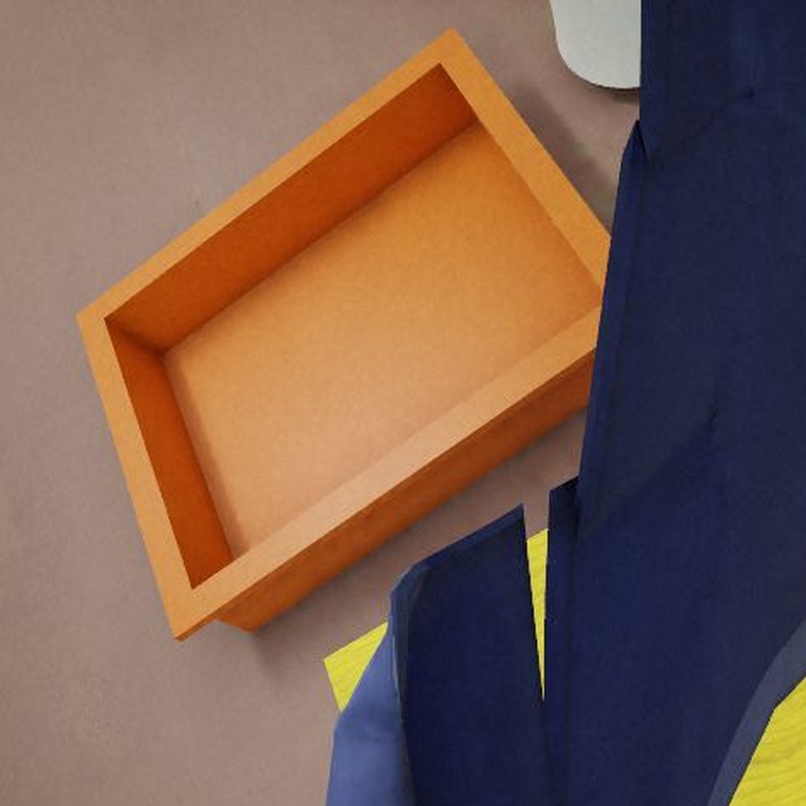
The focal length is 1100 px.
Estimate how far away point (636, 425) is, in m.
0.21
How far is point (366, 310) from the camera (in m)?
0.80
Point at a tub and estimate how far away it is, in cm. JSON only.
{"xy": [230, 398], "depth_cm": 82.8}
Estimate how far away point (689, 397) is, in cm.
23.6
